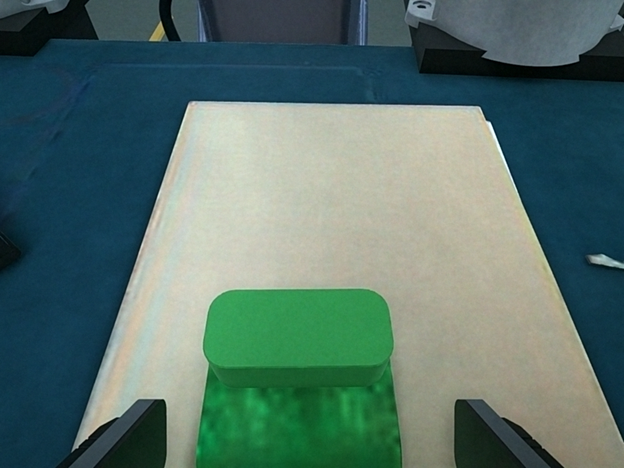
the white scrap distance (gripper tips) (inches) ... 7
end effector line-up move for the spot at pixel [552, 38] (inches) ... right by 7, then up by 8
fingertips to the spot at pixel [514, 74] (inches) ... right by 7, then up by 7, then forward by 8
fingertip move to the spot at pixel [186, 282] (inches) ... left by 2, then up by 1, then forward by 3
